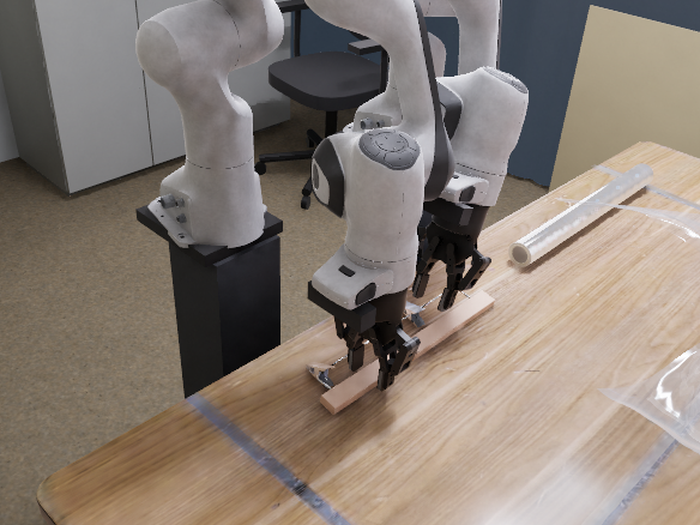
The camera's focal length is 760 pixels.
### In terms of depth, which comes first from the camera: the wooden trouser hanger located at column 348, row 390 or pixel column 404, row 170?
pixel column 404, row 170

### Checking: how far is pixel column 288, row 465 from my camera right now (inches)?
35.8

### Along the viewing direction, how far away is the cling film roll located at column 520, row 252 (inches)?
51.5

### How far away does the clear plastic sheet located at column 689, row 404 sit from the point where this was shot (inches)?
37.8

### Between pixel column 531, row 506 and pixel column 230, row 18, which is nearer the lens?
pixel column 531, row 506

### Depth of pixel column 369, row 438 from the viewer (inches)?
37.5

